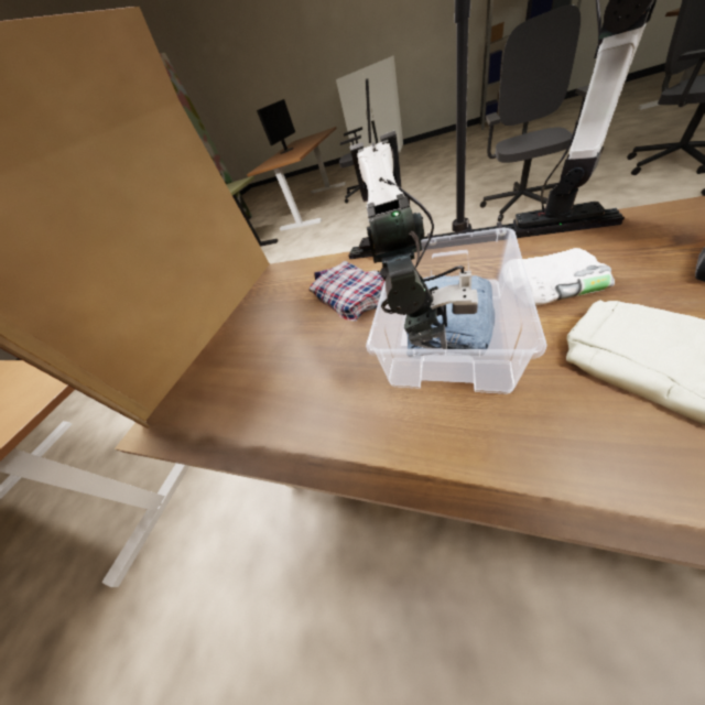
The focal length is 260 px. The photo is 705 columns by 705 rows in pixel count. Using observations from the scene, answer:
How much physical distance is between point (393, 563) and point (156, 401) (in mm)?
971

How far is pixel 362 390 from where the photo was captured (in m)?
0.571

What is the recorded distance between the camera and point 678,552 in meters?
0.300

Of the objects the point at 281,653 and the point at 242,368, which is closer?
the point at 242,368

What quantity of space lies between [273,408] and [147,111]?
87.6cm

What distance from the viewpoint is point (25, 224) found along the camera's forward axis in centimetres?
50.3

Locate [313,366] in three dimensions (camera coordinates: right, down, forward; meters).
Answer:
(-0.101, 0.036, 0.664)

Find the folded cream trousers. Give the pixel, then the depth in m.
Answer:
(604, 348), 0.445 m

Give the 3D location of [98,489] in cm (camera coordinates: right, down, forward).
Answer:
(-107.3, 58.0, 108.2)

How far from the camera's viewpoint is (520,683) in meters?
0.699

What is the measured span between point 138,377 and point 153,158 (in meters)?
0.609

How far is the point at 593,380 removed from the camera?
17.77 inches

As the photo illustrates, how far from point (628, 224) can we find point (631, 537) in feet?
2.603

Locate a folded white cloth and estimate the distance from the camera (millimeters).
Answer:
[589, 275], 555 millimeters

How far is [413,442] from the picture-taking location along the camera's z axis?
1.530 ft

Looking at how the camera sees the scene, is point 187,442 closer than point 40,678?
Yes

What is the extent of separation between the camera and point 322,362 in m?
0.663

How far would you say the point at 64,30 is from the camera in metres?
0.526

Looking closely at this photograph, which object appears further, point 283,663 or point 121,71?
point 283,663
